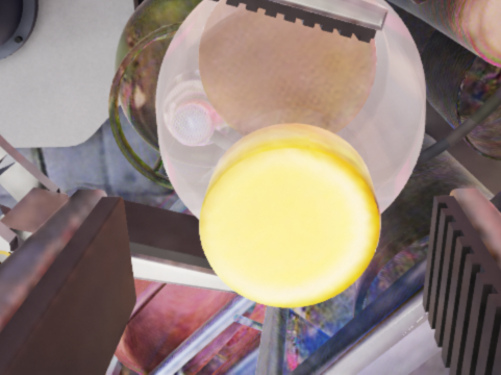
gap fingertips the spot at (20, 155)	0.098m
